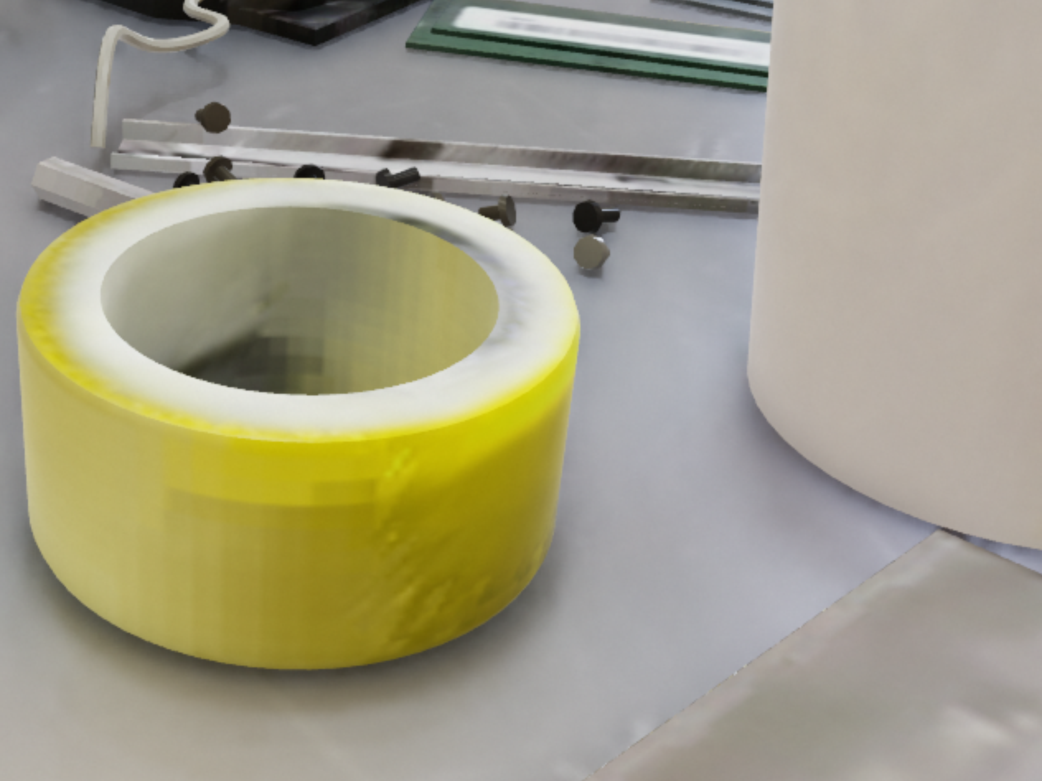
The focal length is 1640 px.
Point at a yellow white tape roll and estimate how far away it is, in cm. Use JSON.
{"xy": [305, 521], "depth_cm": 12.5}
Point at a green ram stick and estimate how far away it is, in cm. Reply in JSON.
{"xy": [635, 48], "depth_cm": 26.2}
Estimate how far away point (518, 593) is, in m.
0.142
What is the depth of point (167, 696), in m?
0.131
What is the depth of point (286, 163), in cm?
21.9
